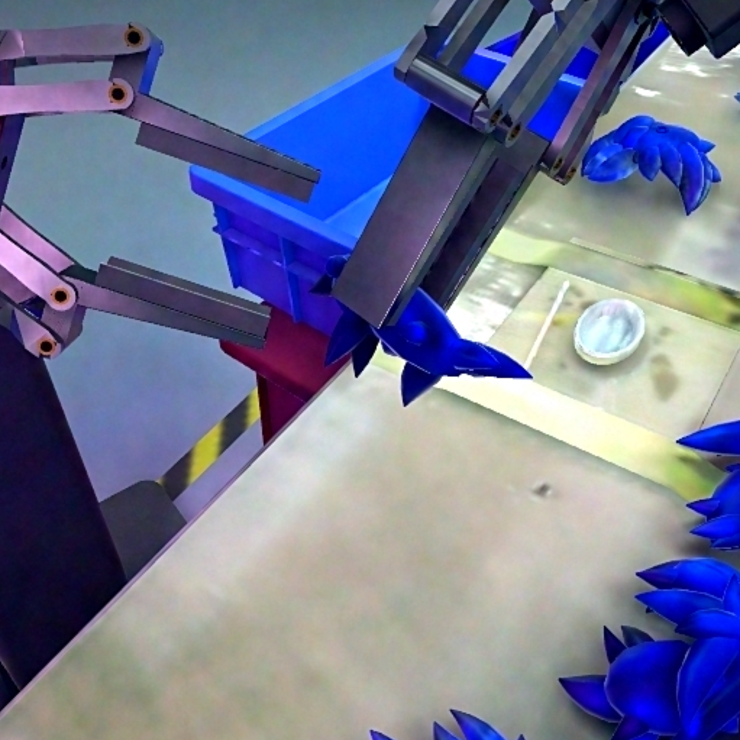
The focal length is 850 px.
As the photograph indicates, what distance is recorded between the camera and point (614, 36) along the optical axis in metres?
0.26

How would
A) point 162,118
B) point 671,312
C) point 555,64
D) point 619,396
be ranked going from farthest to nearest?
point 671,312, point 619,396, point 162,118, point 555,64

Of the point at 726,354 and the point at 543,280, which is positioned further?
the point at 543,280

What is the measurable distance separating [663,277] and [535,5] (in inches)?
9.41

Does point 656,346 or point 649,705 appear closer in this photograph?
point 649,705

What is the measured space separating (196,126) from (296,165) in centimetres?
3.5

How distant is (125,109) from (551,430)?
0.22 metres

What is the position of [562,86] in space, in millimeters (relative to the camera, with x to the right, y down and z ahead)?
(247, -365, 1078)

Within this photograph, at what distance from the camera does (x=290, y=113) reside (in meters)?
1.03

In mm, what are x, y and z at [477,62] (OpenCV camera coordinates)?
(146, -418, 1143)

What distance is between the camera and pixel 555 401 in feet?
1.29

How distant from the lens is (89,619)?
40.07 inches

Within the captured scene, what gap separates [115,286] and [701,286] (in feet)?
1.01

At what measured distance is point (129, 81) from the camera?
0.28 m

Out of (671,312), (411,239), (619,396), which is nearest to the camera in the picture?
(411,239)

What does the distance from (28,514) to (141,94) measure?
68.8 cm

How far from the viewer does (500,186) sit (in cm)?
27.7

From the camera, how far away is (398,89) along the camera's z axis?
1.16 m

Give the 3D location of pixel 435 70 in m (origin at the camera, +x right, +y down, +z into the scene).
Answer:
(0.017, -0.079, 0.222)

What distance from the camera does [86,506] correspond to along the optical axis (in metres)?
0.91

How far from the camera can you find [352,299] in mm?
263

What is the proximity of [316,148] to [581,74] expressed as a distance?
92.8 cm

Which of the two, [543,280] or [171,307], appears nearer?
[171,307]
